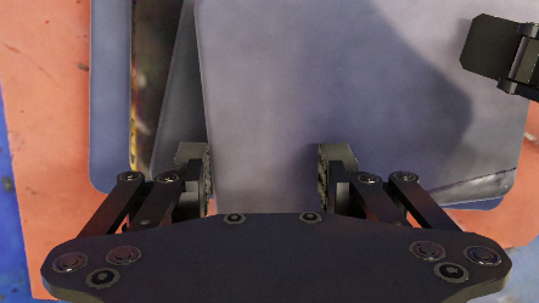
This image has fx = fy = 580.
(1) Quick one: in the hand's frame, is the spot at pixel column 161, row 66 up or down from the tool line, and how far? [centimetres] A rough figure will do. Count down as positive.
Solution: -3
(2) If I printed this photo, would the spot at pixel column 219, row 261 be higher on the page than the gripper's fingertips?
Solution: No
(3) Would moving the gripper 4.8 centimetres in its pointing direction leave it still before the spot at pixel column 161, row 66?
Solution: No
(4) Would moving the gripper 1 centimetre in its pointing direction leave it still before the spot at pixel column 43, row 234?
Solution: Yes
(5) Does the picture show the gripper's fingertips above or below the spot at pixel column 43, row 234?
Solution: Above
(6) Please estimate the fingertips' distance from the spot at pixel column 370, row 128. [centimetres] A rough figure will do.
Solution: 4
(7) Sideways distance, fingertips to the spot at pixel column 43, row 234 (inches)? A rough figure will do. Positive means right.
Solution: -3
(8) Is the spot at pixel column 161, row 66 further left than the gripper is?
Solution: Yes
